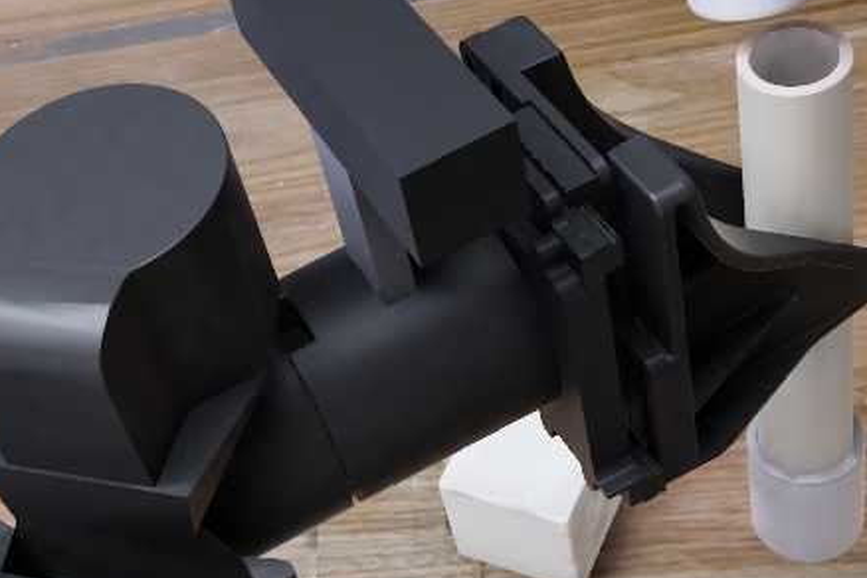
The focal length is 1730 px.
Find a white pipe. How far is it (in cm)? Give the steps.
Position in the image: (792, 74)
Opposite edges: (740, 131), (852, 132)
Apparent span = √((852 - 740)² + (132 - 131)²) = 112 px
Actual span ≈ 2.6 cm
Depth = focal length · actual span / apparent span = 1730 · 2.6 / 112 = 40.2 cm
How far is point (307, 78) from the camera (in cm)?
35.2
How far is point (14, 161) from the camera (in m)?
0.36
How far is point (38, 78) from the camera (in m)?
0.92
